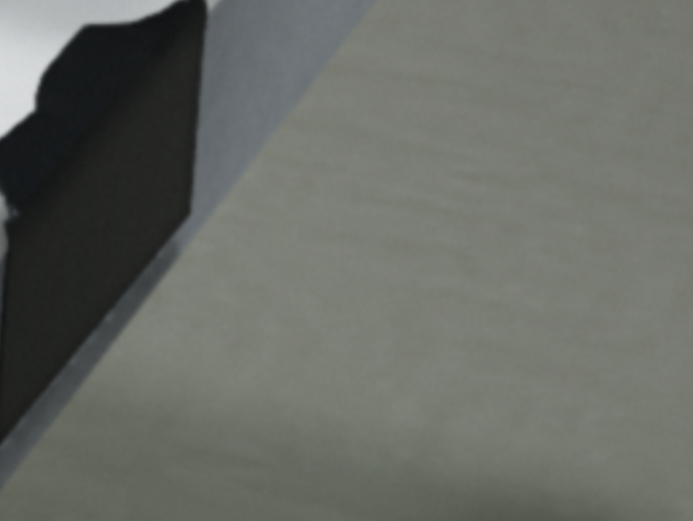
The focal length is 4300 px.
I want to know how far the spot at pixel (84,55) is from the camera. Tell me briefly.
Answer: Close to 37.3 centimetres.
I want to know how far the tape at (95,194) is from the camera. Tell me briefly.
Answer: Close to 37.0 centimetres.
I want to know how far the spot at pixel (522,444) is from the camera. Tell me briefly.
Answer: Close to 175.2 centimetres.
I want to know how far the spot at pixel (457,500) is from the camera. Tell me briefly.
Answer: Close to 171.1 centimetres.
I want to know how far the spot at pixel (130,106) is from the camera. Tell me briefly.
Answer: Close to 37.4 centimetres.
I want to know how far the spot at pixel (546,318) is from the camera. Tell me briefly.
Answer: Close to 184.3 centimetres.
Which is nearer in depth, the spot at pixel (310,157) or the spot at pixel (33,310)? Answer in a sentence.
Answer: Pretty sure it's the spot at pixel (33,310).
What distance separates the spot at pixel (33,310) from the tape at (95,194)? Tell me briefly.
Answer: Somewhere around 1.4 centimetres.
